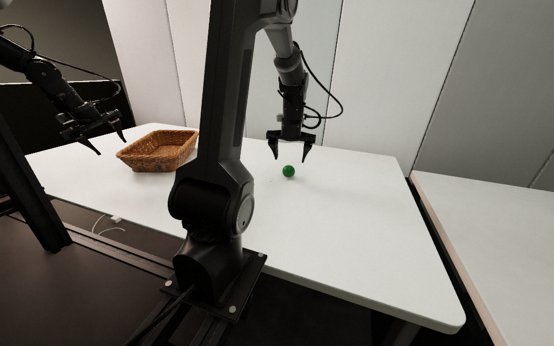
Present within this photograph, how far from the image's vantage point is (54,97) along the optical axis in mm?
493

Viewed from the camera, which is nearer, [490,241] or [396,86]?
[490,241]

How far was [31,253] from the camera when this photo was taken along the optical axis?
37.8cm

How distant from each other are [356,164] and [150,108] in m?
1.22

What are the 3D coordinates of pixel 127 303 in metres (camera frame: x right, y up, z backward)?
(-0.222, -0.193, -0.307)

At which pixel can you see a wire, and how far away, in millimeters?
(136, 339), 237 millimeters

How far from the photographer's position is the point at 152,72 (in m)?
1.14

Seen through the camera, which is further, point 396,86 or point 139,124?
point 139,124

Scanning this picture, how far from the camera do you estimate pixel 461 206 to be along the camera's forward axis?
0.58m

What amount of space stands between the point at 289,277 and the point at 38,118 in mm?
1418

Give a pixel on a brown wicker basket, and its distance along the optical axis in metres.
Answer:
[138,161], 0.652 metres

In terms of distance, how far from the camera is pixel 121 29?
43.03 inches

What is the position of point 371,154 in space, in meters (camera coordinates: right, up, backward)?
(0.424, 0.083, -0.923)

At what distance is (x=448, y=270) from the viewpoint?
430 mm

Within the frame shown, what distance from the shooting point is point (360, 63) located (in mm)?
816

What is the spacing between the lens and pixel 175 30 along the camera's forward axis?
100.2cm

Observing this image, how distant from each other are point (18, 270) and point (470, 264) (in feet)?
2.69

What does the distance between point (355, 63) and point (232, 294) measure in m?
0.89

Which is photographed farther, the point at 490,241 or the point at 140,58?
the point at 140,58
